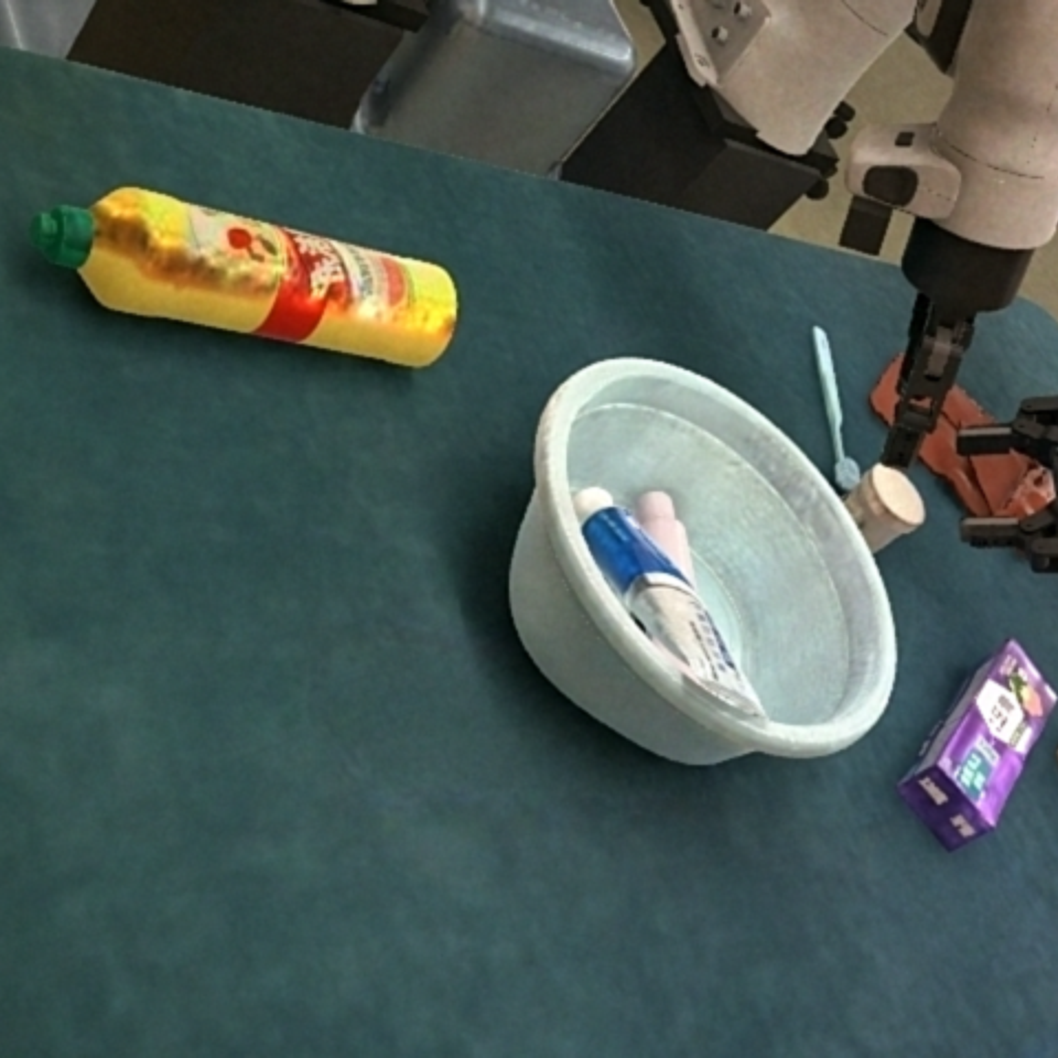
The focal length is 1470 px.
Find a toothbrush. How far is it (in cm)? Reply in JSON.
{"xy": [843, 472], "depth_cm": 112.1}
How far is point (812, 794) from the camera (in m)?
0.902
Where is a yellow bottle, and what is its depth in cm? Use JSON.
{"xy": [157, 270], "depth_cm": 71.9}
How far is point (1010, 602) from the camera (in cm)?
120.6
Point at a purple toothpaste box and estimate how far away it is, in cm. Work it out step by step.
Pixel: (942, 785)
Opposite edges: (939, 720), (1021, 769)
Apparent size = sqrt((1021 - 939)^2 + (769 - 720)^2) = 96 px
True size: about 6.5 cm
Distance from the camera = focal length * true size / apparent size = 1470 * 6.5 / 96 = 99.5 cm
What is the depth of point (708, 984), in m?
0.761
